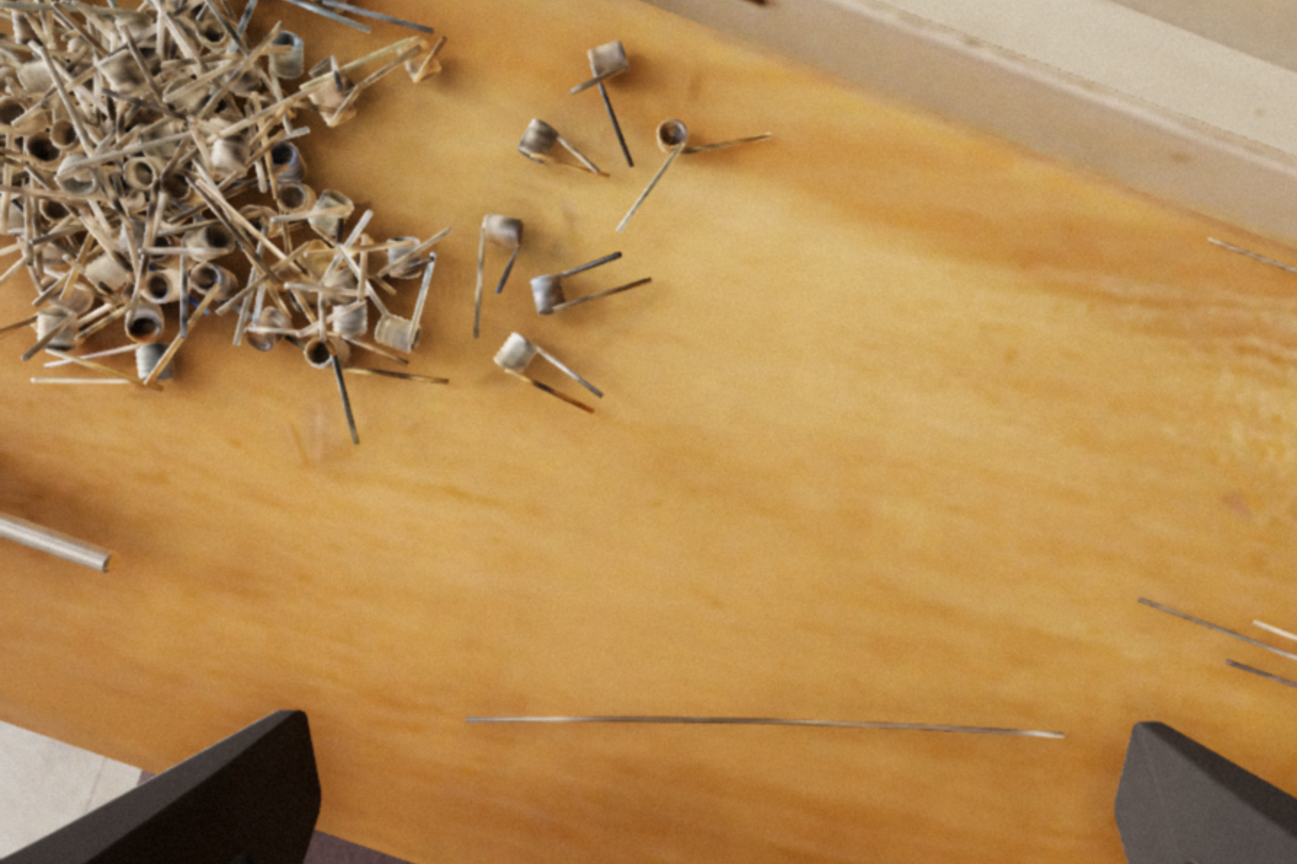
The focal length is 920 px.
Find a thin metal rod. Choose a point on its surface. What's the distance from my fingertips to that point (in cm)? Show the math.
Where the fingertips would meet: pixel (724, 759), depth ≈ 10.6 cm
Thin metal rod: pixel (857, 723), depth ≈ 12.4 cm
Forward = object depth − fingertip depth = 12.4 − 10.6 = 1.8 cm
Right of the fingertips ≈ 1.8 cm
Down from the fingertips ≈ 0.2 cm
Straight-line distance = √(forward² + right² + down²) = √(1.8² + 1.8² + 0.2²) = 2.6 cm
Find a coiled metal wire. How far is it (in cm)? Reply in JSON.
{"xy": [76, 161], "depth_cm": 10.7}
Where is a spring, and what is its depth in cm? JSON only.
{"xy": [538, 131], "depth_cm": 12.1}
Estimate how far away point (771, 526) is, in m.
0.13
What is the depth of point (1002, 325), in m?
0.13
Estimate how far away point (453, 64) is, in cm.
12.5
